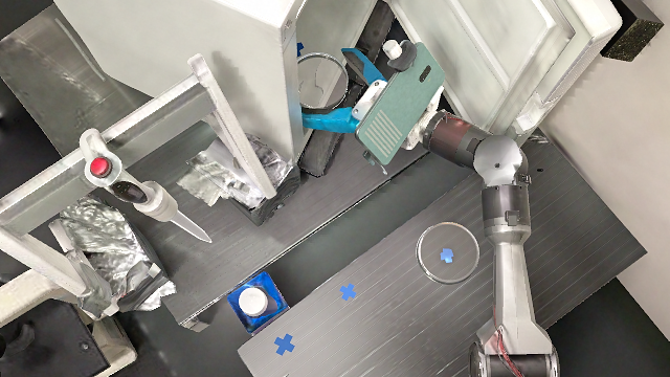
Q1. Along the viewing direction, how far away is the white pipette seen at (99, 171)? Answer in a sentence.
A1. The z-distance from the camera to the white pipette seen at (99, 171) is 73.2 centimetres.

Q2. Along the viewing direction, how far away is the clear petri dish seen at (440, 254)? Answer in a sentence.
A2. The z-distance from the camera to the clear petri dish seen at (440, 254) is 109.6 centimetres.

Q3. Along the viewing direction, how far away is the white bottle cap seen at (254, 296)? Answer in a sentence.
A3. The z-distance from the camera to the white bottle cap seen at (254, 296) is 105.8 centimetres.

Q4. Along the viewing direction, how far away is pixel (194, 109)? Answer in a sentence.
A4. The z-distance from the camera to pixel (194, 109) is 79.3 centimetres.

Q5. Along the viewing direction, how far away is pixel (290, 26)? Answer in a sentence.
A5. The z-distance from the camera to pixel (290, 26) is 72.6 centimetres.

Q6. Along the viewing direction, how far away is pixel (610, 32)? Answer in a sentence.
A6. The z-distance from the camera to pixel (610, 32) is 69.9 centimetres.

